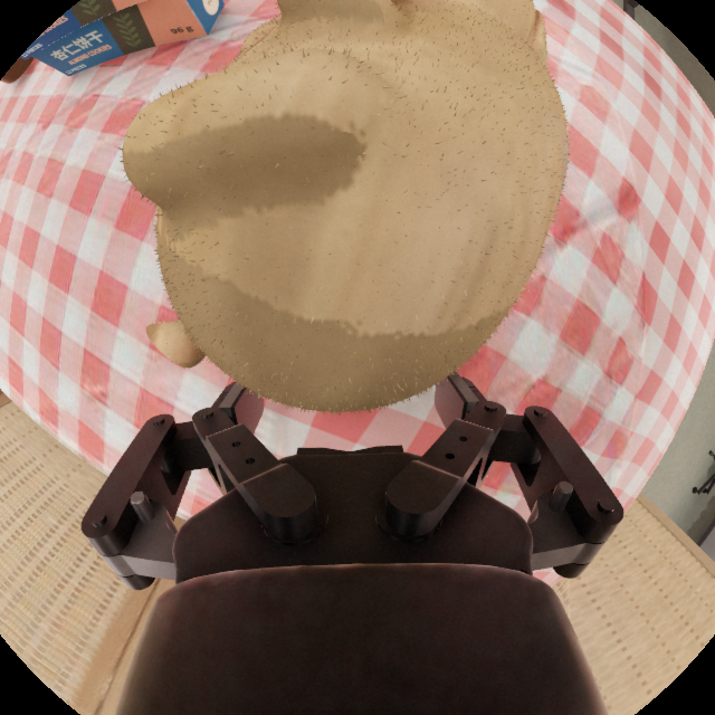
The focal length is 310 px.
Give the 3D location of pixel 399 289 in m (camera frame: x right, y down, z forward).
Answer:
(0.007, -0.011, 0.052)

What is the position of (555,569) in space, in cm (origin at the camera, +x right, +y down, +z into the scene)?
(5.6, 5.9, 6.1)

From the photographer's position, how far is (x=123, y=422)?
0.195 metres

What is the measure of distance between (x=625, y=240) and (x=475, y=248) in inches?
9.33

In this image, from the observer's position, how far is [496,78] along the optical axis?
4.6 cm

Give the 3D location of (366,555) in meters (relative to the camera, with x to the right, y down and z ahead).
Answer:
(0.002, 0.039, 0.053)

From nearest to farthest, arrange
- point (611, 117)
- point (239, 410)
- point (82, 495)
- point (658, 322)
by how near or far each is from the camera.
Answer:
point (239, 410) < point (611, 117) < point (658, 322) < point (82, 495)

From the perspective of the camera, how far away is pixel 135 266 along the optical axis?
0.166m

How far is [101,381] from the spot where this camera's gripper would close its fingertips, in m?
0.199

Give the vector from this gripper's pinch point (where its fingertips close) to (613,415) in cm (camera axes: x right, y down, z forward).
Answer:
(23.4, 3.9, 5.6)

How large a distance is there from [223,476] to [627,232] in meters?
0.302

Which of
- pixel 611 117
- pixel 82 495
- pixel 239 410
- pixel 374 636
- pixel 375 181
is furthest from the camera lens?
pixel 82 495

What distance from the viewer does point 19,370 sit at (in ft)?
0.587

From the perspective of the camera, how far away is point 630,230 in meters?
0.168

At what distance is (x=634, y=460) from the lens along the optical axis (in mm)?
228

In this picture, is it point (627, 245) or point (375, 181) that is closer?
point (375, 181)

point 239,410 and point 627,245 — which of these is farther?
point 627,245

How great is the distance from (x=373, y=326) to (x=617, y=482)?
0.357 meters

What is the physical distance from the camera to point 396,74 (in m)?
0.042

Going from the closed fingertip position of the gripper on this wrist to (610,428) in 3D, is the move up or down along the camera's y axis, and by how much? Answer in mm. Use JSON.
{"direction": "down", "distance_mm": 52}

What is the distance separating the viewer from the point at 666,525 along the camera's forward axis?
32.4cm

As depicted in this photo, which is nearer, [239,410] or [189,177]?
[189,177]

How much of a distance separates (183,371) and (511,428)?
192mm

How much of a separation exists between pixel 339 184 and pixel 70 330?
262 millimetres

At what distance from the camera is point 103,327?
17.5cm

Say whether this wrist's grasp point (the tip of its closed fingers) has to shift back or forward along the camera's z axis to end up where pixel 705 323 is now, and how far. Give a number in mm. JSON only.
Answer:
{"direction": "forward", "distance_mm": 38}

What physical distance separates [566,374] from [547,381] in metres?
0.019
